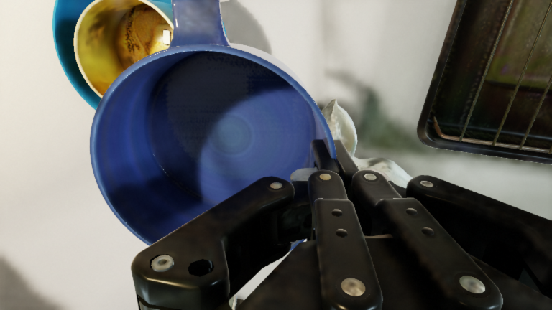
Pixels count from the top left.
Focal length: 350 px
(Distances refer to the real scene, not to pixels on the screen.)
A straight line from the spot at column 290, row 288 to the spot at column 464, row 262 would be 1.6 inches long.
In camera coordinates, the spot at column 54, row 31 has a depth of 9.1 inches.
The range from the camera to the spot at column 115, row 43 is 10.1 inches.
Looking at the spot at column 62, row 64 and the spot at column 464, row 262, the one further back is the spot at column 62, row 64.
Along the camera's viewing axis, the spot at column 154, row 141 is 7.8 inches out.
Seen from the camera, the spot at column 111, row 158 lies at a depth of 6.5 inches.
The distance between the camera and the spot at column 290, row 288 comes out to 3.1 inches.
Going straight from the spot at column 54, row 31 to the spot at column 115, row 43 covers 1.5 inches.
